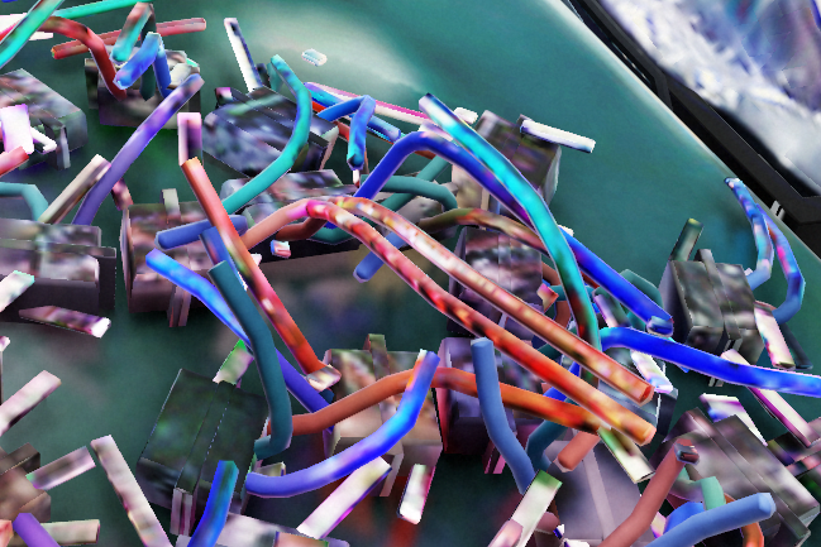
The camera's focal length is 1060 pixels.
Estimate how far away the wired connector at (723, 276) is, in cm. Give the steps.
Physical span ≈ 3.0 cm
Edges: (660, 282), (800, 271)
Apparent span = √((800 - 660)² + (282 - 271)²) = 140 px
Distance from the camera = focal length · physical span / apparent span = 1060 · 3.0 / 140 = 22.7 cm
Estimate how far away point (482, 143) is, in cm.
16.9
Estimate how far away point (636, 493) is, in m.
0.178
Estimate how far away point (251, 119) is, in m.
0.240
